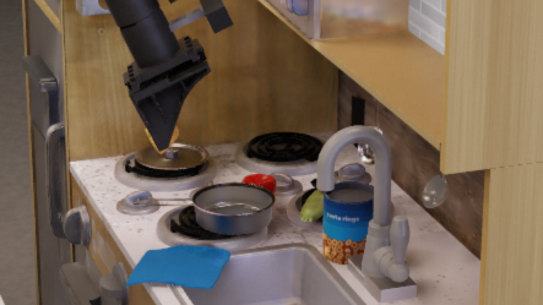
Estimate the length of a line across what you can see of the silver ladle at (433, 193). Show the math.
Real size ≈ 3.8 cm
Edge pixels: (423, 204), (446, 181)
Size in pixels = sqrt((446 - 423)^2 + (204 - 181)^2) = 33 px
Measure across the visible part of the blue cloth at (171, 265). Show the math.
Real size ≈ 9.9 cm
Edge pixels: (137, 263), (222, 268)
Size in pixels = sqrt((222 - 137)^2 + (268 - 263)^2) = 85 px
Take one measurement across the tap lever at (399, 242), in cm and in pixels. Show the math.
Real size ≈ 5.6 cm
Edge pixels: (399, 215), (399, 264)
Size in pixels = 264 - 215 = 49 px
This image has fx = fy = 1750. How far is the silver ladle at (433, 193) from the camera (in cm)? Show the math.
Depth = focal length * real size / size in pixels = 1750 * 3.8 / 33 = 201.5 cm
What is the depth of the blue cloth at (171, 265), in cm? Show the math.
Depth = focal length * real size / size in pixels = 1750 * 9.9 / 85 = 203.8 cm
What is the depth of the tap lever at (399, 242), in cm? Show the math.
Depth = focal length * real size / size in pixels = 1750 * 5.6 / 49 = 200.0 cm
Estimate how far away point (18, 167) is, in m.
3.951
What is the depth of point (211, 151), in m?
2.381
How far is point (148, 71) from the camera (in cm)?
207.6
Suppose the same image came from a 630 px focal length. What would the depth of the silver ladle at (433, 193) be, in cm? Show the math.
Depth = focal length * real size / size in pixels = 630 * 3.8 / 33 = 72.5 cm
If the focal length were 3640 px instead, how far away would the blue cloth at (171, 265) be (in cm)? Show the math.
Depth = focal length * real size / size in pixels = 3640 * 9.9 / 85 = 424.0 cm
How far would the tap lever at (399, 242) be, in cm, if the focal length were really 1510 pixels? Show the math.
Depth = focal length * real size / size in pixels = 1510 * 5.6 / 49 = 172.6 cm
